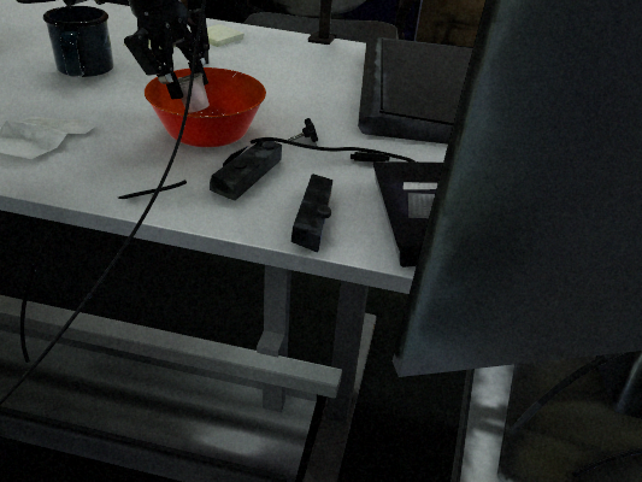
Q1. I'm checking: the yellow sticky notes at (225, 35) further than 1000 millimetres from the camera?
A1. Yep.

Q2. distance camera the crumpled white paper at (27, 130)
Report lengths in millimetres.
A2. That's 906 millimetres.

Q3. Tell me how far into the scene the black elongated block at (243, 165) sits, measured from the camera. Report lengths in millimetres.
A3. Its depth is about 838 millimetres.

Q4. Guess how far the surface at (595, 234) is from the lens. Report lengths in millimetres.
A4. 321 millimetres from the camera.

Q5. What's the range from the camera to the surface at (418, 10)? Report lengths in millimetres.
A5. It's 2472 millimetres away.

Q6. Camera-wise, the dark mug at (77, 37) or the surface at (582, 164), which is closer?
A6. The surface at (582, 164) is closest.

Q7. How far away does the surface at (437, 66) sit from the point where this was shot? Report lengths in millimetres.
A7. The depth is 1175 millimetres.

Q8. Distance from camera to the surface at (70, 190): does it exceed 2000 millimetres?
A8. Nope.

